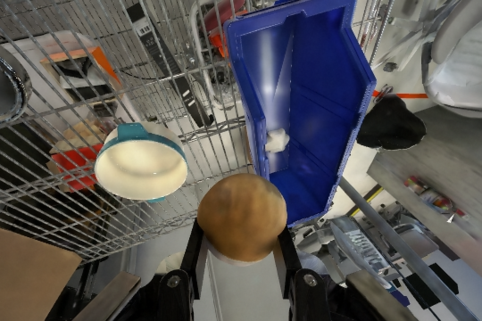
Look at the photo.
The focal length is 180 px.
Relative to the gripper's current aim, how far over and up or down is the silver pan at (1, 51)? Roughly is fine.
Left by 24 cm, up by 12 cm.

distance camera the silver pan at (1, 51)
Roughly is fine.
18 cm.

